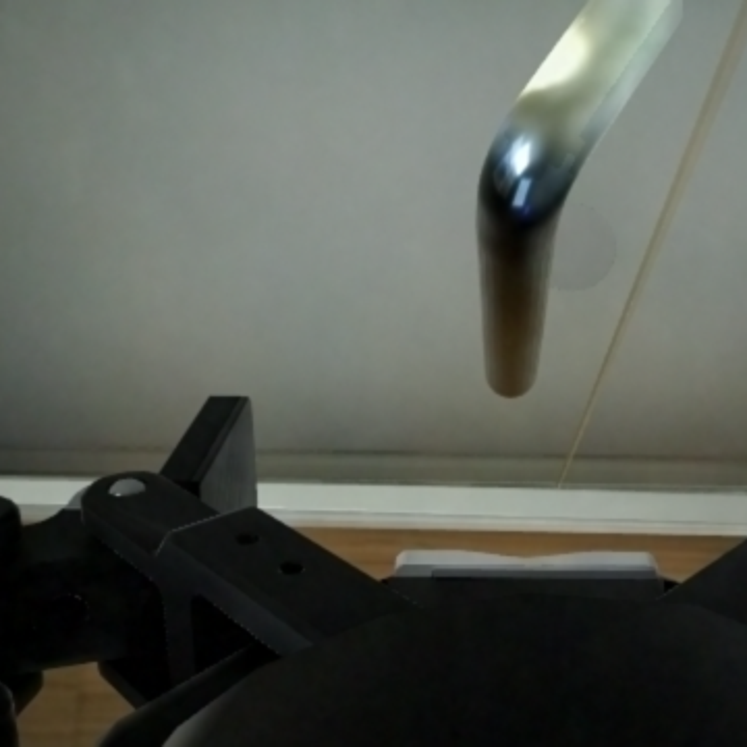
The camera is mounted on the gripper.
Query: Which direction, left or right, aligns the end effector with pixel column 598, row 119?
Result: Pixel column 598, row 119? right.
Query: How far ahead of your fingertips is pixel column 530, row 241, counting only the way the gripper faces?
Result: Around 5.5 cm forward.
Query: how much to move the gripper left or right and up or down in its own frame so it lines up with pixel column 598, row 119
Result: You'd move 1.8 cm right and 4.9 cm up.
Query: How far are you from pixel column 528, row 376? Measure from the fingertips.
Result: Roughly 18.1 cm.
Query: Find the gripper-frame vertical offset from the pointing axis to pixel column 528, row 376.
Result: The gripper should go 5.0 cm down.
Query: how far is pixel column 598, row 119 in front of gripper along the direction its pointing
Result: 4.5 cm more.
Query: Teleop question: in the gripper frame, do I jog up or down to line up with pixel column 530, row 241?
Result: The gripper should go up.
